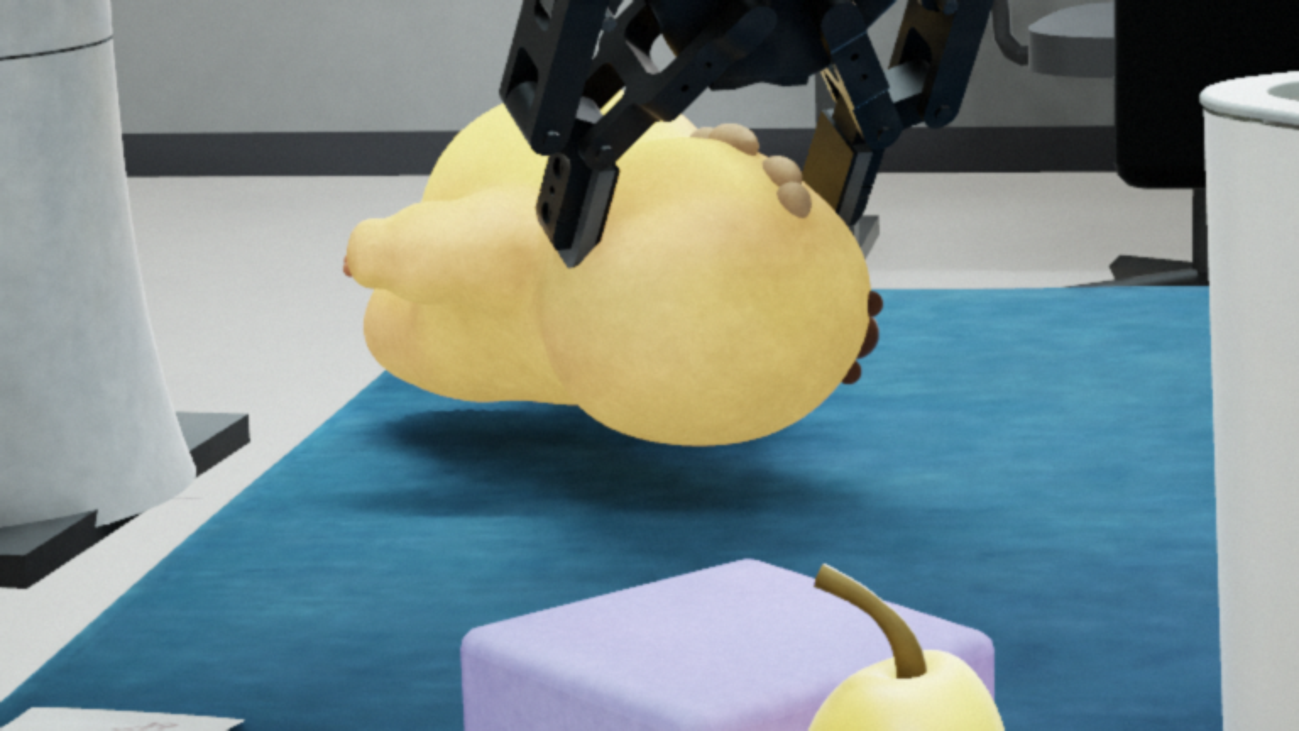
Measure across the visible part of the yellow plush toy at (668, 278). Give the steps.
Physical span ≈ 16.5 cm
Edges: (353, 229), (881, 311)
Apparent span = √((881 - 353)² + (311 - 229)²) = 534 px
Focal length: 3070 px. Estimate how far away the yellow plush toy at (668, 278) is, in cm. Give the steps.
Distance from the camera = focal length × physical span / apparent span = 3070 × 16.5 / 534 = 94.9 cm
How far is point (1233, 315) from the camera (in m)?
0.557
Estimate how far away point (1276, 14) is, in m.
2.219
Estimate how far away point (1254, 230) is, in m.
0.548
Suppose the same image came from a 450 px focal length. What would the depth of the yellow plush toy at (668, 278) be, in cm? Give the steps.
Distance from the camera = focal length × physical span / apparent span = 450 × 16.5 / 534 = 13.9 cm
